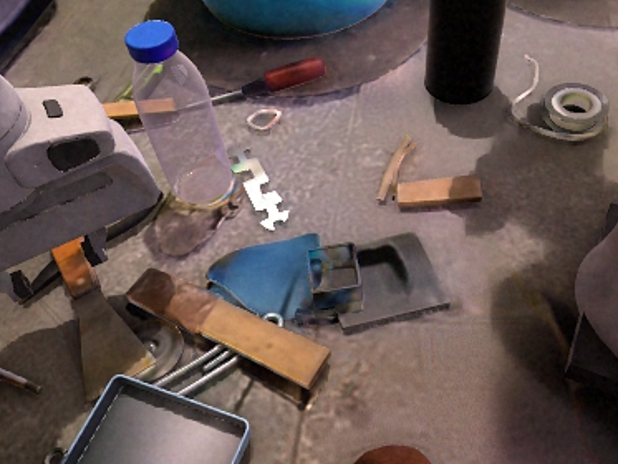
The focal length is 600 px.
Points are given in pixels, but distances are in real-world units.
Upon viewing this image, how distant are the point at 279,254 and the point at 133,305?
0.449ft

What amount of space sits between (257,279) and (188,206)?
129 millimetres

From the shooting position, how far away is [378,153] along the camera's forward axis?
630mm

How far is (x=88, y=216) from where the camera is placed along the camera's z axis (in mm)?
466

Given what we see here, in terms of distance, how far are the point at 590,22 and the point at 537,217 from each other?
34.0cm

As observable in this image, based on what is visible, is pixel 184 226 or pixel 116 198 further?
pixel 184 226

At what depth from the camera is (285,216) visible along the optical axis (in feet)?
1.914

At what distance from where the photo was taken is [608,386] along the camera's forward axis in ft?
1.437

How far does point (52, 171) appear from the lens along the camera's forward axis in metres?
0.406

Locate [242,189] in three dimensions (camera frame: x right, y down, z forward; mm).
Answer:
(-67, -44, 618)

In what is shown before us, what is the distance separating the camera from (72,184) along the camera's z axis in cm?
44.3

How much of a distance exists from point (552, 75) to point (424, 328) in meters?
0.369

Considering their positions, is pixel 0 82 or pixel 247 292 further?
pixel 247 292

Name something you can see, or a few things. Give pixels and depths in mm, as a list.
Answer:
- dark gray bracket (395, 275): 526 mm
- clear plastic bottle (199, 173): 568 mm
- black cylindrical canister (469, 14): 569 mm
- red handled screwdriver (300, 75): 695 mm

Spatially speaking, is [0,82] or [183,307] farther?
[183,307]

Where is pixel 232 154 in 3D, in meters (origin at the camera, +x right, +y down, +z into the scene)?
(-0.081, -0.083, 0.644)

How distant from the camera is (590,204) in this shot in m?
0.558

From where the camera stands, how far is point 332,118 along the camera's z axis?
0.670m
